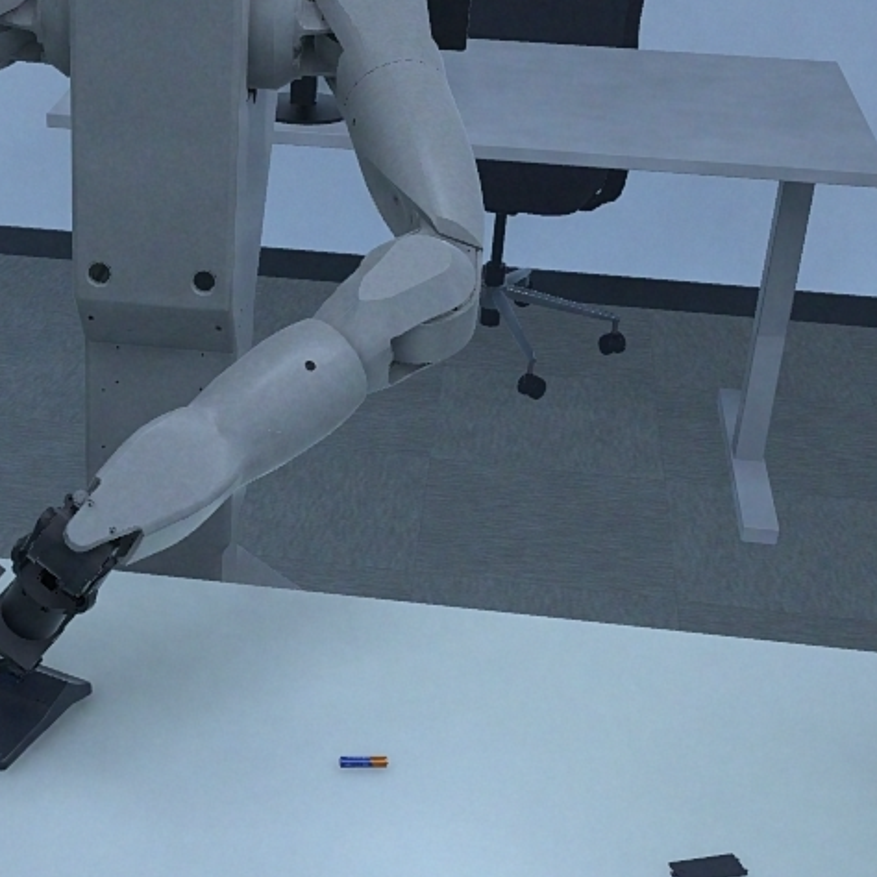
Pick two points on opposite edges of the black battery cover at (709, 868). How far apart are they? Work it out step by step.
Real span ≈ 6.5 cm
Opposite edges: (669, 874), (741, 864)
Span in pixels = √((741 − 669)² + (874 − 864)²) = 73 px
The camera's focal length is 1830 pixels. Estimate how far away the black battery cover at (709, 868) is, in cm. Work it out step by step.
Depth = focal length × real span / span in pixels = 1830 × 6.5 / 73 = 162.9 cm
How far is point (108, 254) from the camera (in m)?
2.055
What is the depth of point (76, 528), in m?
1.549
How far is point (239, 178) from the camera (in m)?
2.018
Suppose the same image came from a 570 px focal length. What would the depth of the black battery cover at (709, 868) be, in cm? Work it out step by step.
Depth = focal length × real span / span in pixels = 570 × 6.5 / 73 = 50.8 cm
